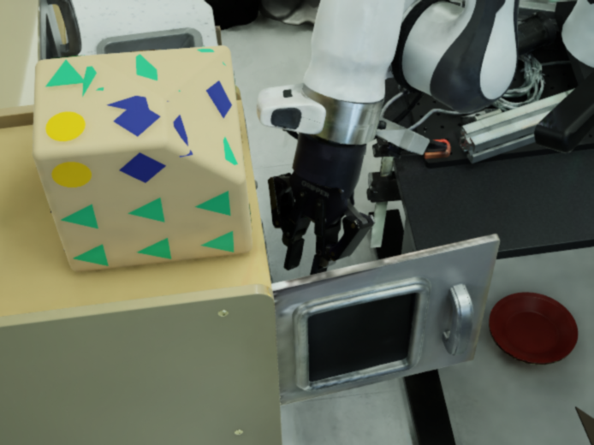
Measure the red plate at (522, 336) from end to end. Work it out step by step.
Actual size ≈ 17.5 cm
Endpoints: (493, 307), (574, 348)
Size in the image = √((574 − 493)² + (348 − 307)²) = 91 px
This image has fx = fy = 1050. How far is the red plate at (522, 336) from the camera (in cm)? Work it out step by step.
Distance = focal length × actual size ÷ size in the image = 1050 × 17.5 ÷ 91 = 201.9 cm
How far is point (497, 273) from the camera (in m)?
2.225
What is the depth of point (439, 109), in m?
1.499
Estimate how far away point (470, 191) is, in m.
1.458
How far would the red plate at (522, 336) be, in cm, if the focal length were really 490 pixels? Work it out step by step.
Distance = focal length × actual size ÷ size in the image = 490 × 17.5 ÷ 91 = 94.2 cm
